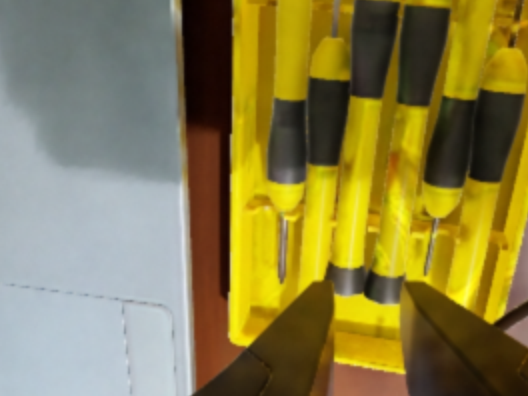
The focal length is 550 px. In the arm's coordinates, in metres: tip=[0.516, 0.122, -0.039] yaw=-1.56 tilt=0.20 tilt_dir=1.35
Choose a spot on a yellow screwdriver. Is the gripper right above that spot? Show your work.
Yellow screwdriver: pixel (381, 19)
Spot straight below the gripper: (383, 234)
Offset right in the image: about -0.003 m
Offset up in the image: about 0.053 m
Image right, in the arm's axes = (cos(yaw), sin(yaw)) = (cos(-1.56), sin(-1.56)) = (0.011, -1.000)
Image up, in the arm's axes = (-sin(yaw), cos(yaw)) = (1.000, 0.011)
Move = offset right * image right + offset up * image up = -0.003 * (0.011, -1.000) + 0.053 * (1.000, 0.011) = (0.053, 0.004) m
Goal = tip + move = (0.516, 0.122) + (0.053, 0.004) = (0.569, 0.126) m
Distance to move = sqrt(0.053^2 + 0.004^2) = 0.053 m
Lined up (within 0.02 m)? 0.053 >= 0.02, so no
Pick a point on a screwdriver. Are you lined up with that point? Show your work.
Screwdriver: pixel (447, 157)
Spot straight below the gripper: (383, 234)
Offset right in the image: about 0.014 m
Offset up in the image: about 0.022 m
Image right, in the arm's axes = (cos(yaw), sin(yaw)) = (cos(-1.56), sin(-1.56)) = (0.011, -1.000)
Image up, in the arm's axes = (-sin(yaw), cos(yaw)) = (1.000, 0.011)
Move = offset right * image right + offset up * image up = 0.014 * (0.011, -1.000) + 0.022 * (1.000, 0.011) = (0.022, -0.014) m
Goal = tip + move = (0.516, 0.122) + (0.022, -0.014) = (0.538, 0.108) m
Distance to move = sqrt(0.022^2 + (-0.014)^2) = 0.026 m
Lined up (within 0.02 m)? 0.026 >= 0.02, so no
